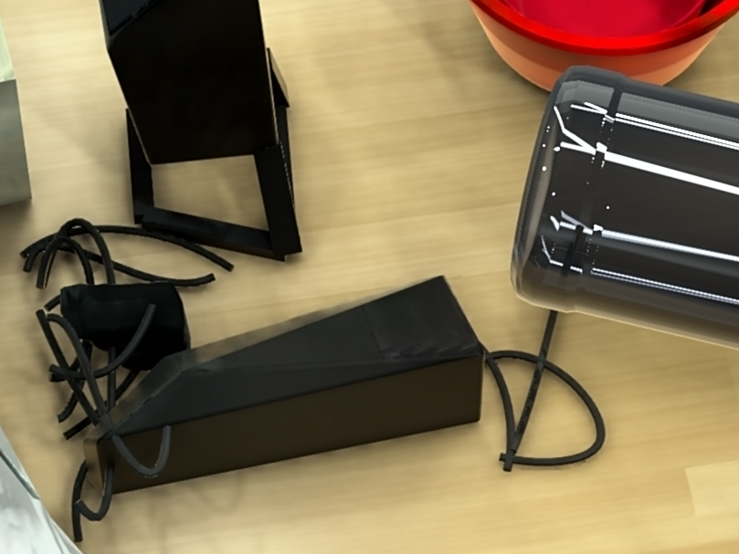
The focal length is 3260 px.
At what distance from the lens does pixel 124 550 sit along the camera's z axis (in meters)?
1.302

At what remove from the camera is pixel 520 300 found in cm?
135.8

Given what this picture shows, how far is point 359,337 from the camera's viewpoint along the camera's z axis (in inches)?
50.66

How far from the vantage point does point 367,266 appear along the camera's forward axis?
1.366 meters

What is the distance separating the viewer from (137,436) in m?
1.274

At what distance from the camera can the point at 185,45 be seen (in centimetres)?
126.5

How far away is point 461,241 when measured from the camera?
137.2 centimetres

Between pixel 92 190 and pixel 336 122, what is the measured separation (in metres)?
0.109

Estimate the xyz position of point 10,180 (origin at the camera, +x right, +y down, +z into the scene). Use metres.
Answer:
(-0.148, -0.040, 1.349)

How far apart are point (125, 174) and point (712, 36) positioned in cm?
25.5

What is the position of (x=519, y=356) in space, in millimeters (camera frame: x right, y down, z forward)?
(61, 33, 1340)

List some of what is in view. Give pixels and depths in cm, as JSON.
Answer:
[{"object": "black speaker", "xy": [343, 402], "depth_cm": 128.8}, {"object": "dark container", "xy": [654, 160], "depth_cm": 127.7}]

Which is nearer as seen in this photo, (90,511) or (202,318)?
(90,511)

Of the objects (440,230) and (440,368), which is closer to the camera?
(440,368)

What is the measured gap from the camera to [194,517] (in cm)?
130.9

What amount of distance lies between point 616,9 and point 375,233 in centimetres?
15.1

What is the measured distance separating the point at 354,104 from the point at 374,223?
0.060 meters
